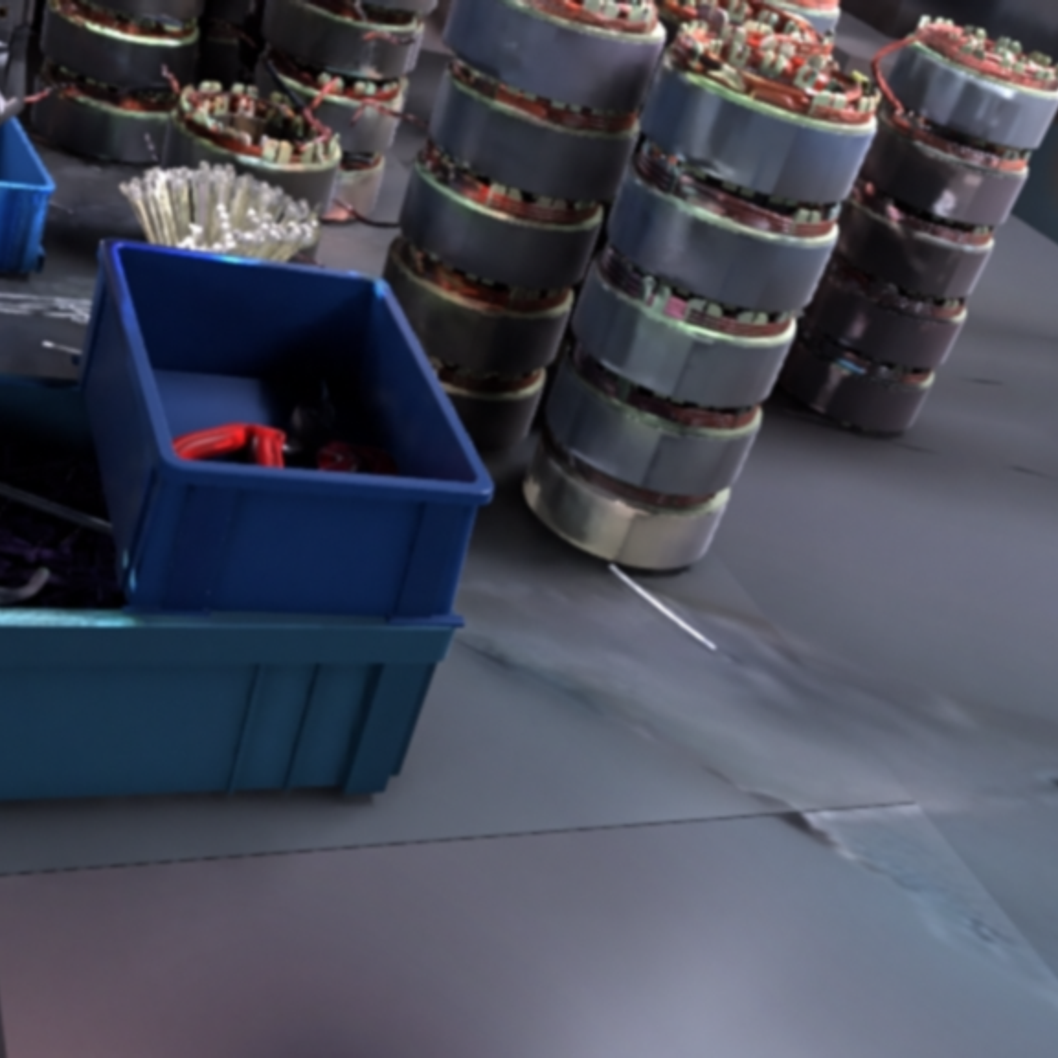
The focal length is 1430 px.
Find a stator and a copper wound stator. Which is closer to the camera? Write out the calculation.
Stator: at (827, 114), depth ≈ 72.0 cm
Copper wound stator: at (81, 28), depth ≈ 110.1 cm
Comparison: 72.0 < 110.1
Closer: stator
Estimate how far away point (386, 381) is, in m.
0.676
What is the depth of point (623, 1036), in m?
0.555
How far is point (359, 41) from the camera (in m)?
1.110
